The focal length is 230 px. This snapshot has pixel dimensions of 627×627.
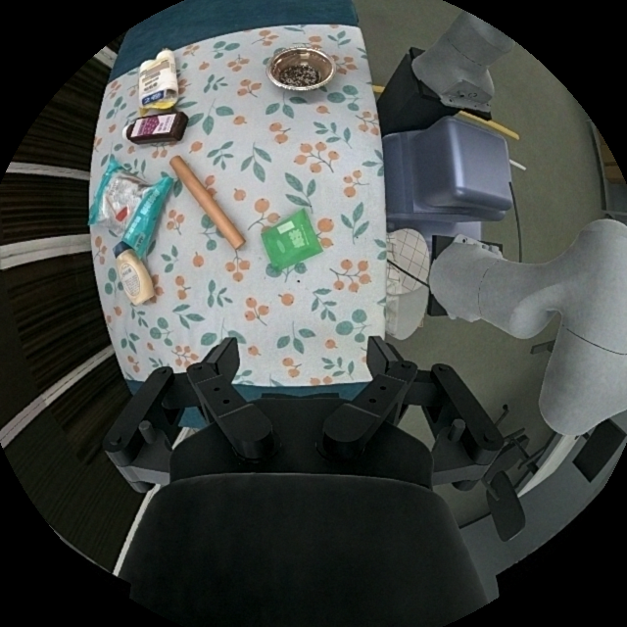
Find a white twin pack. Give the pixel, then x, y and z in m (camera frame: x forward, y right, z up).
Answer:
[167, 96], at (0.265, -0.306, 0.454)

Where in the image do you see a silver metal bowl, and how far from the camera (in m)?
[291, 54], 0.255 m

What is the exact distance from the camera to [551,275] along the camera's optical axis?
0.164 metres

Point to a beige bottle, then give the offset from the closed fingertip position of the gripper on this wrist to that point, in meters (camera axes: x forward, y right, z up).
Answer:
[128, 259], offset (0.213, -0.374, 0.135)

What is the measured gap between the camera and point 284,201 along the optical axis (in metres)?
0.391

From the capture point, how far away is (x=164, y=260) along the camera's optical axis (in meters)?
0.410

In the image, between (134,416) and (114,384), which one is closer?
(134,416)

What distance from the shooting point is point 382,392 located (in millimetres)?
78

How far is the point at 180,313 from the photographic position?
0.449m

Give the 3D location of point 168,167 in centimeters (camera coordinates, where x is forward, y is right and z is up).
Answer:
(35.0, -29.8, 30.2)

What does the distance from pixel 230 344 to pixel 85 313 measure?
94.0 centimetres

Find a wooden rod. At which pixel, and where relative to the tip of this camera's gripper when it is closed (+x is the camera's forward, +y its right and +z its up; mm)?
(217,211), offset (213, -166, 206)

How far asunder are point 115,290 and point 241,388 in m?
0.400

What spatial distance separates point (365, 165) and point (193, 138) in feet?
1.154

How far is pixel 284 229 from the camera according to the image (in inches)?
15.62

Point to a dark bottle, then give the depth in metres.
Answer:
(164,122), 0.284 metres

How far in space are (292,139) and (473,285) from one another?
411mm

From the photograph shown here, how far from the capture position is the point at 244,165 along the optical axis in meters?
0.364

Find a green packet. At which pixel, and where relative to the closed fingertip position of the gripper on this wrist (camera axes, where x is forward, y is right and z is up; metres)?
(283, 254), offset (0.258, -0.047, 0.130)

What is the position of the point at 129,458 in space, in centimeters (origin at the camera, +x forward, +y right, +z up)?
(5.0, -6.1, -4.8)

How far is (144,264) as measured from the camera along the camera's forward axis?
0.410m

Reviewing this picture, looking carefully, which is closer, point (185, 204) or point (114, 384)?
point (185, 204)

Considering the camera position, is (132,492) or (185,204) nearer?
(185,204)
